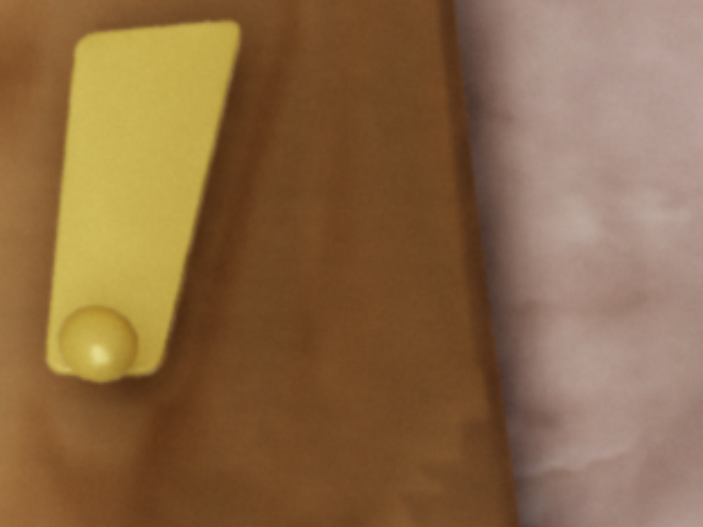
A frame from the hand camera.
true distance the spot at pixel (432,507) to the spot at pixel (661,5) - 3.1 inches.
lens-to-spot at pixel (360,426) distance - 5.4 inches.
the spot at pixel (82,437) camera distance - 5.3 inches.
Distance (the spot at pixel (360,426), the spot at pixel (328,73)) - 1.9 inches.
depth at the spot at pixel (328,73) - 5.6 inches.
the spot at pixel (491,32) z distance from camera - 6.0 inches.
